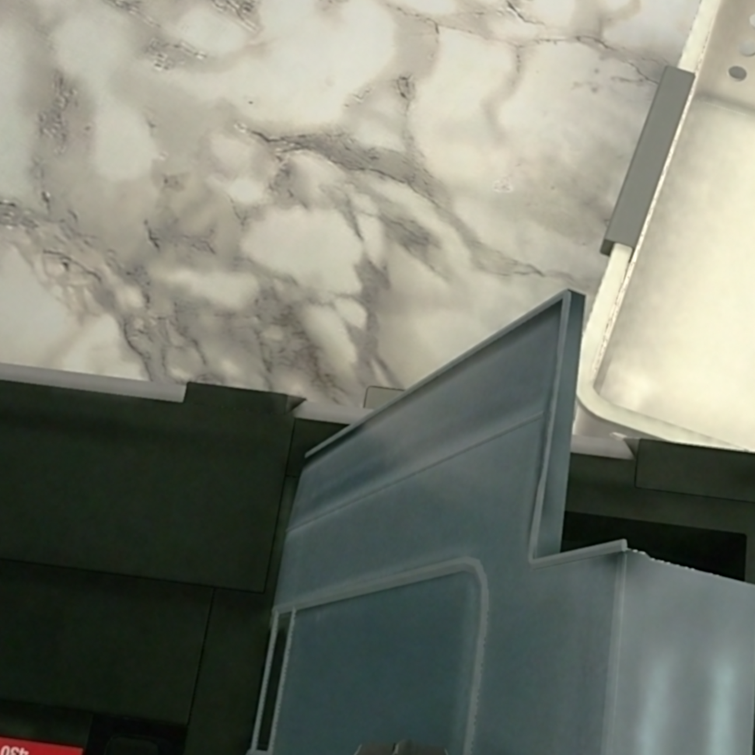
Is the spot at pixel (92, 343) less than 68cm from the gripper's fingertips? yep
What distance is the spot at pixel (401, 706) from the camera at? 14.5cm
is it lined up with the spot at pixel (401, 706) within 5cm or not yep
